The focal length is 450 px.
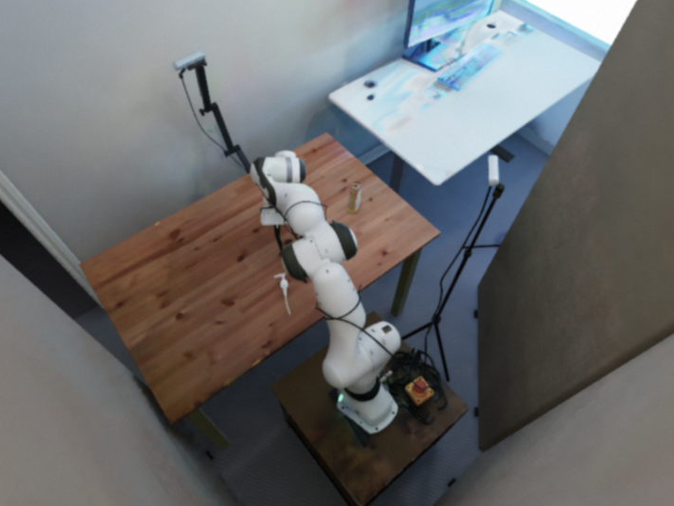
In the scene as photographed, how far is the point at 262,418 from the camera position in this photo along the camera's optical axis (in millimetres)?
2092

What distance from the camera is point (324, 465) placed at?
1.85 m

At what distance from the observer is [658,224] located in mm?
965

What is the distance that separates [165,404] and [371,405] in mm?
654

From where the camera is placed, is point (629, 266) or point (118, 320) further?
point (118, 320)

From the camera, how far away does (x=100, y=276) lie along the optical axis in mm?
1648

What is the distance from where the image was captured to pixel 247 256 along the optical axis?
1.71 metres

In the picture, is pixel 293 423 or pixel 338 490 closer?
pixel 338 490

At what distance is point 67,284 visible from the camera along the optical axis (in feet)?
8.09

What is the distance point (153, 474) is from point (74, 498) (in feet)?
1.43

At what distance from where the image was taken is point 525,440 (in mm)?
1280

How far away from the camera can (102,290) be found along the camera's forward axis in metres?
1.62

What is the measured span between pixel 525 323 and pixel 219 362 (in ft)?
3.63

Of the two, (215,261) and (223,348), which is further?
(215,261)

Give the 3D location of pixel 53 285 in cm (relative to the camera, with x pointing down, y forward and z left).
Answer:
(18.0, 246.2, 157.0)

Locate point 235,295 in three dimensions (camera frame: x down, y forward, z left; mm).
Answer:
(155, 1614, 367)

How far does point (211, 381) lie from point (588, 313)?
1136 millimetres
